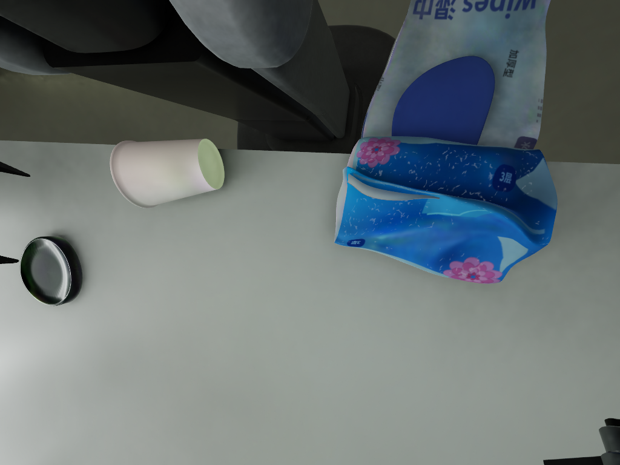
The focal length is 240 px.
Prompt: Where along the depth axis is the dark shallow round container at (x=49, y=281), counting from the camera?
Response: The camera is 0.358 m from the dark shallow round container at (x=49, y=281).

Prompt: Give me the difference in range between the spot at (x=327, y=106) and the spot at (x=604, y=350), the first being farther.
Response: The spot at (x=327, y=106) sits 0.201 m further back.

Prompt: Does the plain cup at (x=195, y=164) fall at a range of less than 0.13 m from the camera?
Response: Nope.

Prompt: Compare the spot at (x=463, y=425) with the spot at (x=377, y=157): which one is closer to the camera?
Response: It looks like the spot at (x=377, y=157) is nearer.

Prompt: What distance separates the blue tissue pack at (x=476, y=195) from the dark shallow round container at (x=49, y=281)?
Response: roughly 0.544 m

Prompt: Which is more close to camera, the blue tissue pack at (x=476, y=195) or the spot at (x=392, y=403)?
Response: The blue tissue pack at (x=476, y=195) is closer to the camera.

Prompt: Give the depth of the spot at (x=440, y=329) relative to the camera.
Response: It's roughly 0.238 m from the lens.

